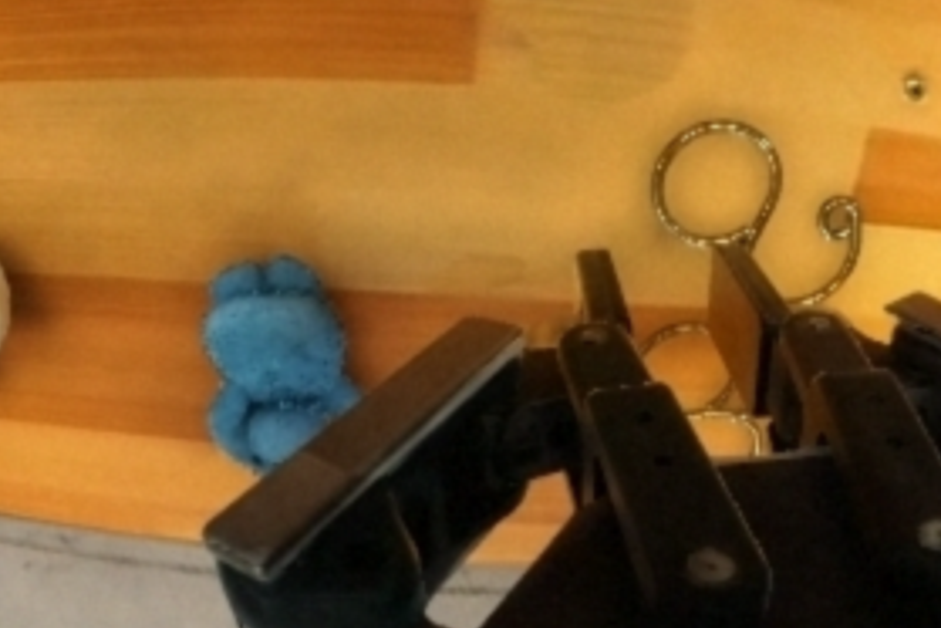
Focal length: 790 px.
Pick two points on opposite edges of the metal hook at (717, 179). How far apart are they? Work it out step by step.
Physical size ≈ 3.6 cm
Opposite edges: (686, 242), (745, 125)
Size in the image = √((745 - 686)² + (242 - 125)²) = 131 px
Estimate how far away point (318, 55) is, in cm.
18.5
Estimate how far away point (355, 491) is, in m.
0.089
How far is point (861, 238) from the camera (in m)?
0.215
